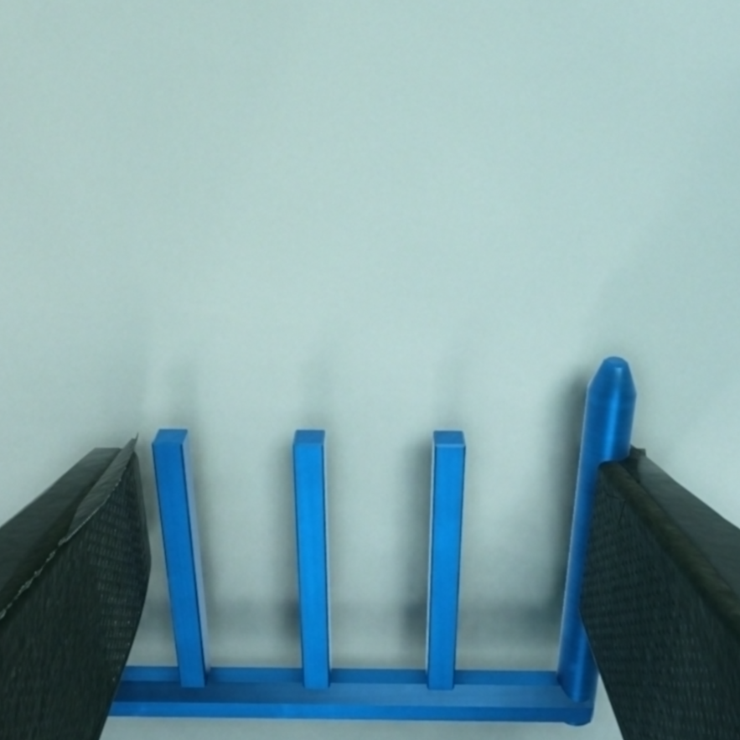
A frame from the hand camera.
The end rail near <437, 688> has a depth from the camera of 13cm.
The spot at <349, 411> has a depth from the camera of 12cm.
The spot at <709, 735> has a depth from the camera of 8cm.
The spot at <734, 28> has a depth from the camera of 10cm.
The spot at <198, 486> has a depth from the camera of 13cm.
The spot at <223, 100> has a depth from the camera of 10cm.
